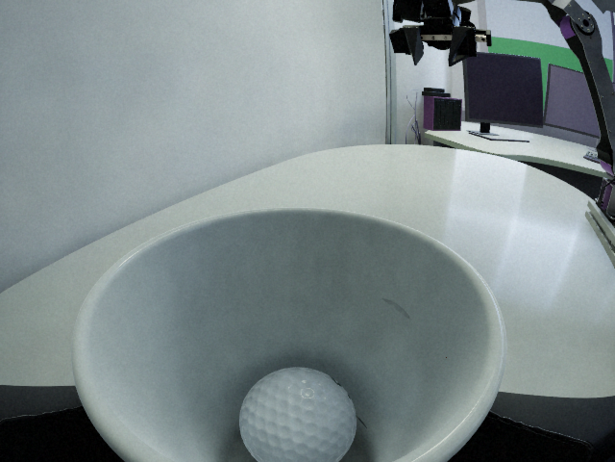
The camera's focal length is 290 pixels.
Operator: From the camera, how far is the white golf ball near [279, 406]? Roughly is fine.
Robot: 8cm
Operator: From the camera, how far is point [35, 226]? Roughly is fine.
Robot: 38cm
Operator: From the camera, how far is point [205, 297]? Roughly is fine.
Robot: 9cm
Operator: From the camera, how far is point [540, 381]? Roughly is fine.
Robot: 18cm
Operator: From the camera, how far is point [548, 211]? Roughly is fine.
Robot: 48cm
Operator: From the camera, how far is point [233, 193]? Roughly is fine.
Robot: 66cm
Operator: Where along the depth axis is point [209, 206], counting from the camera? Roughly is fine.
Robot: 60cm
